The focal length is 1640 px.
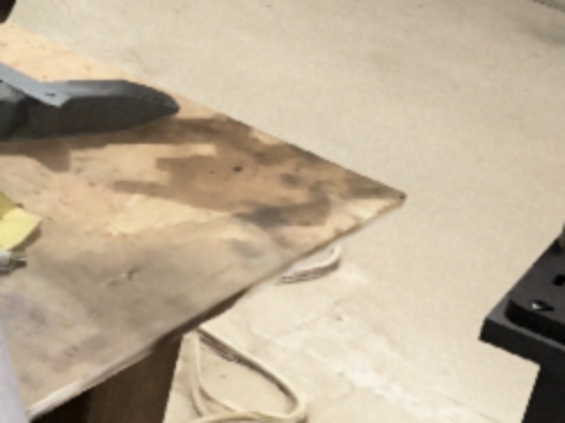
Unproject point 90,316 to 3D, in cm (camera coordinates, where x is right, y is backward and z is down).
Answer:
(-8.0, -68.8, 4.4)

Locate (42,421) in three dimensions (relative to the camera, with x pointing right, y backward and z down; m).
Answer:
(-0.123, -0.847, 0.108)

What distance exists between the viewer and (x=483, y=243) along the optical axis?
2055mm

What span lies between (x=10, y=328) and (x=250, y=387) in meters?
0.957

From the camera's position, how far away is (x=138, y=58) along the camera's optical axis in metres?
2.377

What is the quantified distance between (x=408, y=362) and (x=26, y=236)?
3.409 feet

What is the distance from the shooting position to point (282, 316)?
1759mm

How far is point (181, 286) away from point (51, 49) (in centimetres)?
28.1

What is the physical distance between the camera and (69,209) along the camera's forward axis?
2.546 ft

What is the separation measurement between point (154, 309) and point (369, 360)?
1.026m

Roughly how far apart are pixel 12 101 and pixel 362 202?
0.620 ft

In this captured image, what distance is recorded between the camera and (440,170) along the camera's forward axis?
224.6 centimetres

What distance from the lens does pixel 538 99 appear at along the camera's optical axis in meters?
2.619

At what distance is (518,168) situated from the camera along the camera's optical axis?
2.321 meters

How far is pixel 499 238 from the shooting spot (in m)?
2.079

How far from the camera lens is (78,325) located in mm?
679

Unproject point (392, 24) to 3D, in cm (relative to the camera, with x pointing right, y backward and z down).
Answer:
(18.8, -281.1, -32.1)
